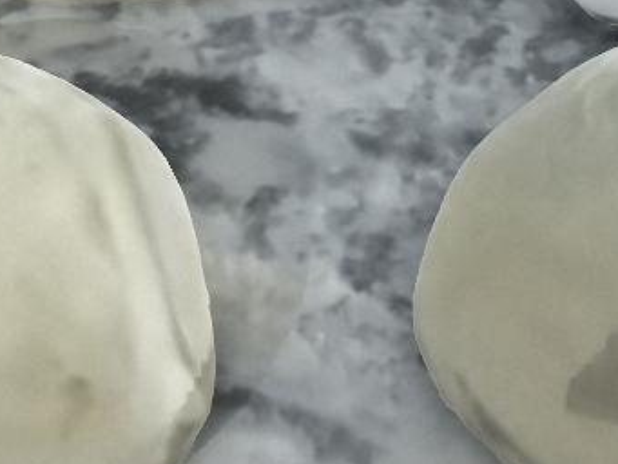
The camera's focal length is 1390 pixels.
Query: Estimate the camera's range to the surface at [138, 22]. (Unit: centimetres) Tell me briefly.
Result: 49.0 cm or so.
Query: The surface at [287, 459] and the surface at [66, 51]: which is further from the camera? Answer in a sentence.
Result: The farther one is the surface at [66, 51].
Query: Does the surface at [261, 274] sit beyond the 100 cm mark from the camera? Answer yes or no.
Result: No
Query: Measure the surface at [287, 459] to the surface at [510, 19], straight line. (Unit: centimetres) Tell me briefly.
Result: About 19.3 cm, straight-line.
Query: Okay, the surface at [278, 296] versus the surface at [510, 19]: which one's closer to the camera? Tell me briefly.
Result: Going with the surface at [278, 296].
